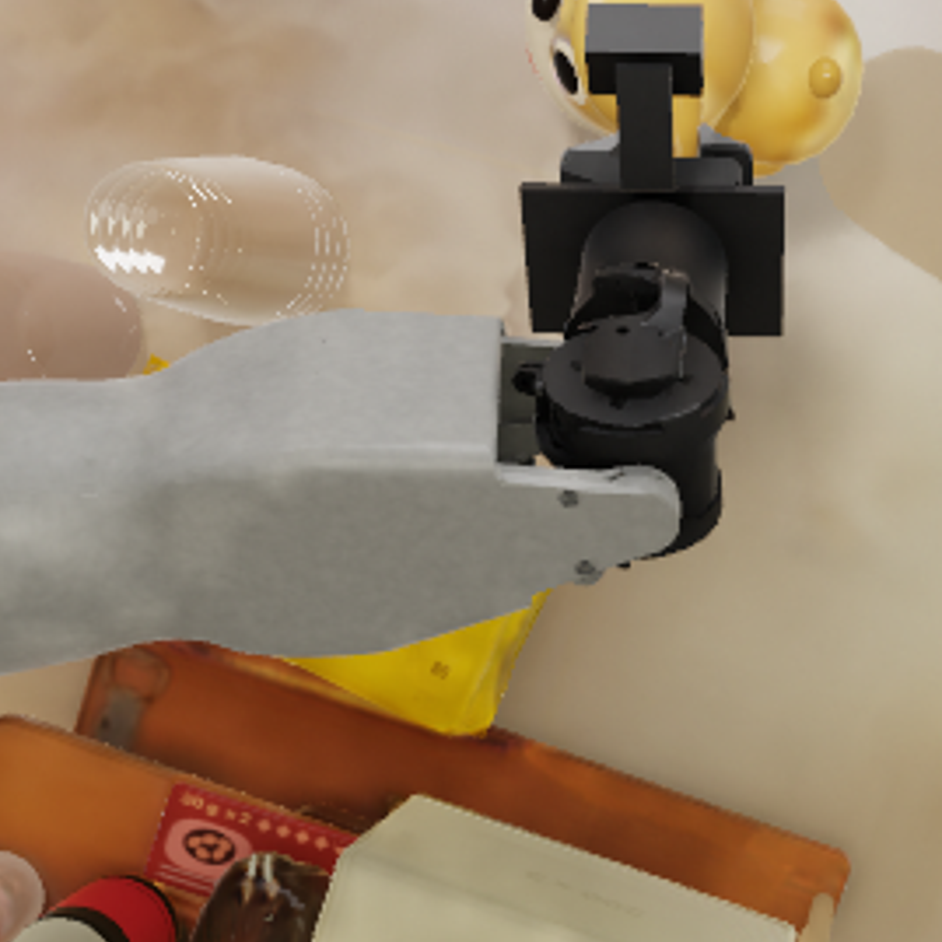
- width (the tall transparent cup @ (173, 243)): 6.8 cm
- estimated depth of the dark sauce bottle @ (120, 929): 88.8 cm
